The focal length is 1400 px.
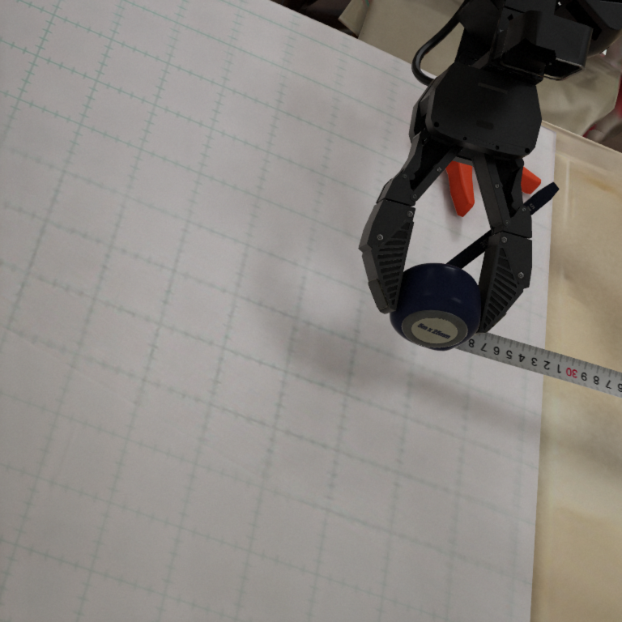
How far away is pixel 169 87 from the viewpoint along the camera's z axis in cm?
112.1

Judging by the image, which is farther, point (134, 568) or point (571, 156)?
point (571, 156)

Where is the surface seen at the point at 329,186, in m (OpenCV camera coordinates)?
(0.015, -0.101, 1.135)

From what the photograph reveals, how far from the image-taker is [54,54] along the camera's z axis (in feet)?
3.58

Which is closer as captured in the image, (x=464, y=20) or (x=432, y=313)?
(x=432, y=313)

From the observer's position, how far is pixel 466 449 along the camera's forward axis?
104.9cm

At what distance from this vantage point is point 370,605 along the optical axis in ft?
3.10

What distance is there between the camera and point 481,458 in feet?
3.45

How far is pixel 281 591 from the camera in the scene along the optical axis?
922 millimetres

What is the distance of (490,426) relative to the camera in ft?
3.52

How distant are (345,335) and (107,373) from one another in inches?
7.75

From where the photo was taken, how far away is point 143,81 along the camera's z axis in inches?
43.84

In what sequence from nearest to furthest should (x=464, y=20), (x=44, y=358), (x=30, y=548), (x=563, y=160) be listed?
(x=30, y=548) → (x=44, y=358) → (x=464, y=20) → (x=563, y=160)

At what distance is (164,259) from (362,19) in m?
0.82

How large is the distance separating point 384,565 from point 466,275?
209mm

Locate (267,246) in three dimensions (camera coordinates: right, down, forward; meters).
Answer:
(-0.033, -0.049, 1.075)

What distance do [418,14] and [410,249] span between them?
0.69 m
